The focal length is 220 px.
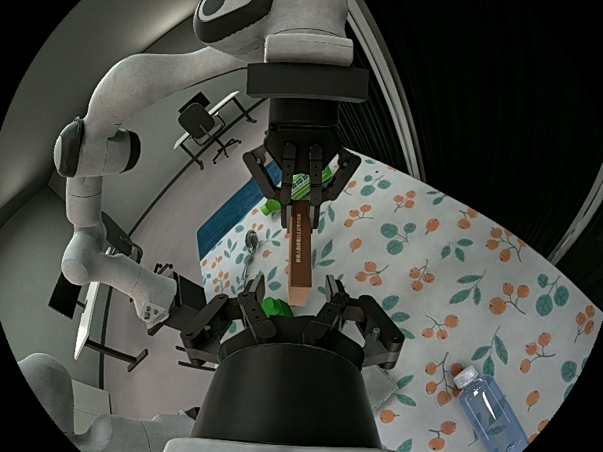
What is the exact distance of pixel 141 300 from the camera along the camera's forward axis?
0.533 m

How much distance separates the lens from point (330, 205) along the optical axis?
0.514 metres

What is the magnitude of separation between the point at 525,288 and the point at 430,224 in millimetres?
214

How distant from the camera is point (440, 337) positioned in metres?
0.244

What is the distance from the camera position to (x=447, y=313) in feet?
0.846

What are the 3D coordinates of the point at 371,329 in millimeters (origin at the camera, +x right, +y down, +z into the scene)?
(47, 69, 129)

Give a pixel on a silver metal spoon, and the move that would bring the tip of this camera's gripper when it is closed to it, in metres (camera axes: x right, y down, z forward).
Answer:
(252, 235), offset (-0.122, -0.031, 0.353)

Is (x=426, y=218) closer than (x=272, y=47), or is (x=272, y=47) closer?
(x=272, y=47)

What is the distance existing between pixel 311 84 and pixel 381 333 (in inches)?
6.86

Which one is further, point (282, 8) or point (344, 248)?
point (344, 248)

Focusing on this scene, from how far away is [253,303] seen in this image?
0.464ft

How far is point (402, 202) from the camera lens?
0.413 metres

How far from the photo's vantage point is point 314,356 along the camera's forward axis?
7.2 centimetres

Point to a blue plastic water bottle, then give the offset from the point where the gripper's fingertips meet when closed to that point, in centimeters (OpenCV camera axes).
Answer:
[477, 394], offset (21.1, 13.9, -6.8)

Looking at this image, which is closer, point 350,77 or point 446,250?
point 350,77

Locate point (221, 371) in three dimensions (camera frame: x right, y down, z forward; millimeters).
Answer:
(-32, 59, 70)

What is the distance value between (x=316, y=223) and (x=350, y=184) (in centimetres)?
29.7

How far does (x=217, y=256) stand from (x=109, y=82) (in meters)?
0.543

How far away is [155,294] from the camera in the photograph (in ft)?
1.836
